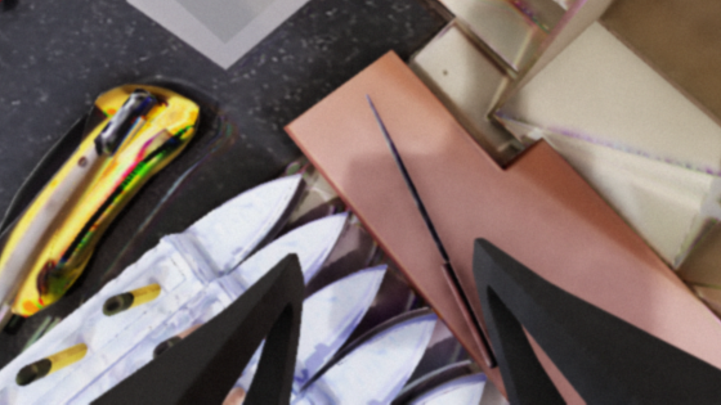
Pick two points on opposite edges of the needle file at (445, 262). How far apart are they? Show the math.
Physical size ≈ 13.1 cm
Endpoints: (365, 94), (495, 367)
Size in the image = √((495 − 365)² + (367 − 94)²) = 302 px
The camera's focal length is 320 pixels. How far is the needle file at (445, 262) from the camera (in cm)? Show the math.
Depth = focal length × physical size / size in the image = 320 × 13.1 / 302 = 13.9 cm
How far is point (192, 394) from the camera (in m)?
0.05
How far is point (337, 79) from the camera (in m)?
0.19
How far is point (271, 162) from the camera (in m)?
0.18
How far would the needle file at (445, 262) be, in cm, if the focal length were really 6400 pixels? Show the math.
Depth = focal length × physical size / size in the image = 6400 × 13.1 / 302 = 277.6 cm
